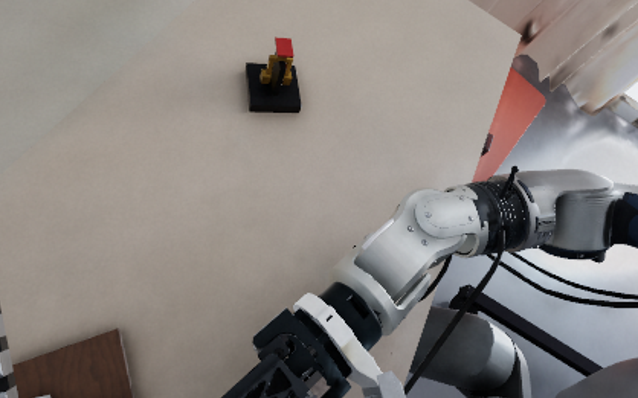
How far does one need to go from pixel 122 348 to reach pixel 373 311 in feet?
0.651

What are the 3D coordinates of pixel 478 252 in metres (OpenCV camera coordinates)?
(0.128, 0.041, 0.311)

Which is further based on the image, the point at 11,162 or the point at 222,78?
the point at 222,78

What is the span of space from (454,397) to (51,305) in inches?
45.51

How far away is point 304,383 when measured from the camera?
0.216 m

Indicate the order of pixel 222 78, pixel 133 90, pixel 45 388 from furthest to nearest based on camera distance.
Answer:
pixel 222 78 → pixel 133 90 → pixel 45 388

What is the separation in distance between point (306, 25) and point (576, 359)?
1262 mm

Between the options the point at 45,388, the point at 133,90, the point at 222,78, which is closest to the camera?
the point at 45,388

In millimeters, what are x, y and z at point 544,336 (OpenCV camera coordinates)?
(683, 408, 1185)

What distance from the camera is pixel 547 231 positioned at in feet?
1.026

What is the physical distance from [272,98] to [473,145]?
0.267 meters

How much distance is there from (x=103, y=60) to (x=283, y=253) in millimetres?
269

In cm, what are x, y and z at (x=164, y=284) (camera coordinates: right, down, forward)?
(-13.0, 7.1, 35.5)

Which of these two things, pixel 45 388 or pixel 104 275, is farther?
pixel 104 275

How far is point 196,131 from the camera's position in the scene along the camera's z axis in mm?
412

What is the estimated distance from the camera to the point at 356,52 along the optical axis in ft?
1.670

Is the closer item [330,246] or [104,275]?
[104,275]

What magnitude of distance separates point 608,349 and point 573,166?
0.733 metres

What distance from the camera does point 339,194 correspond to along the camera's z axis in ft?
1.408

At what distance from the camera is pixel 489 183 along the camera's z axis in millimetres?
320

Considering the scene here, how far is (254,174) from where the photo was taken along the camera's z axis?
0.412 meters

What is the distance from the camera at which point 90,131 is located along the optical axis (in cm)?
38.5

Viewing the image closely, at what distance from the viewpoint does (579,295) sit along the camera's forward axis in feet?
4.683
